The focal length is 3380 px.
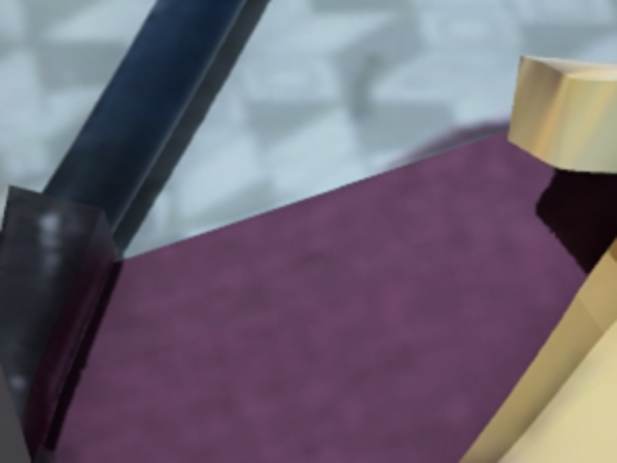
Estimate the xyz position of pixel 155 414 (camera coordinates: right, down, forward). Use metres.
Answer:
(-0.026, 0.032, 0.588)

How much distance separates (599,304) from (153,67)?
10.3 centimetres

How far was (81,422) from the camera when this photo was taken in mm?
590

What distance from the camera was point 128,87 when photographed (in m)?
0.623

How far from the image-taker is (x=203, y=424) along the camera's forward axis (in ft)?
1.919

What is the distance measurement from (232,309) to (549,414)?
66 millimetres

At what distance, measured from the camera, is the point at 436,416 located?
0.578m

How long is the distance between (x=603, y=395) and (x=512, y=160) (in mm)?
63

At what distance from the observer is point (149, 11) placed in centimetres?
64.2

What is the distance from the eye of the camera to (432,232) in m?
0.607

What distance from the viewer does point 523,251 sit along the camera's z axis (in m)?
0.600

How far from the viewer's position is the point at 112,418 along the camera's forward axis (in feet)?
1.934

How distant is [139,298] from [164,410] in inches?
1.08

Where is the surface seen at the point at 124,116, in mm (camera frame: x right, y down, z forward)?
(-34, -21, 619)

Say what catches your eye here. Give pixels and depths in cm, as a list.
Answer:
- wheeled nippers (48, 236): 60.1 cm
